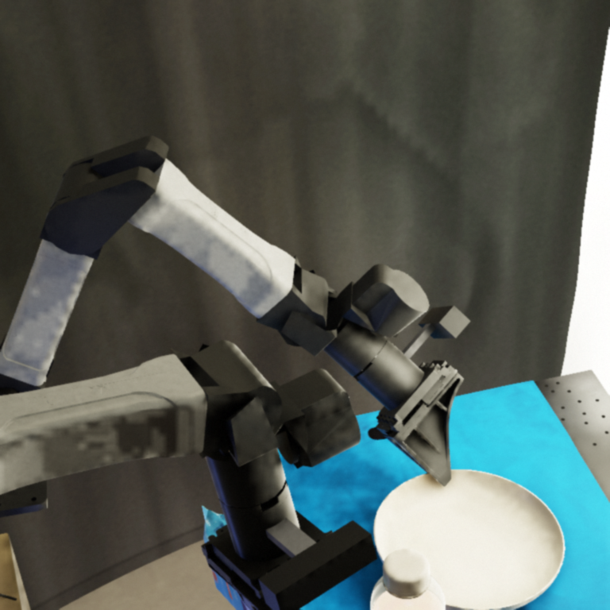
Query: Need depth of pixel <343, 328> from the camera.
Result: about 4.3 feet
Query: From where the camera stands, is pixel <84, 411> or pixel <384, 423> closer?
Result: pixel <84, 411>
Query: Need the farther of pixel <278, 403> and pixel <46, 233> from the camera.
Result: pixel <46, 233>
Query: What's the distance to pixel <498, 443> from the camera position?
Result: about 4.7 feet
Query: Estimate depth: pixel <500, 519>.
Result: about 4.3 feet
